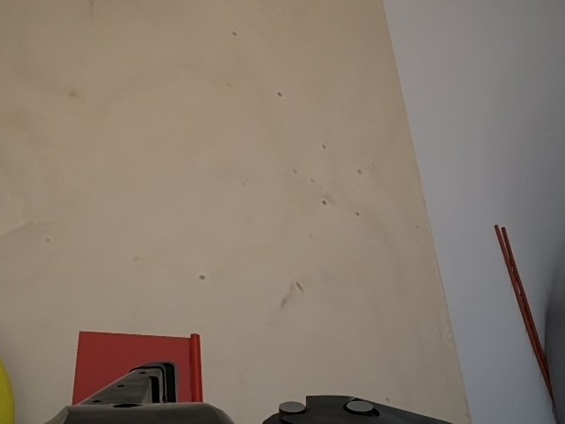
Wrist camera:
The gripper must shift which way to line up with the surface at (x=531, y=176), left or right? right
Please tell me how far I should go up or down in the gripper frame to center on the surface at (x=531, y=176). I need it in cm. 2.2 centimetres up
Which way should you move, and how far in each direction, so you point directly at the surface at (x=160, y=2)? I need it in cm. 3.8 centimetres left / 10.5 centimetres up
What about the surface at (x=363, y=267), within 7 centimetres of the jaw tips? no
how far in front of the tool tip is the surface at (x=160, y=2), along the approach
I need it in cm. 22.7 centimetres
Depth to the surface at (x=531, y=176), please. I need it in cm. 39.3 centimetres
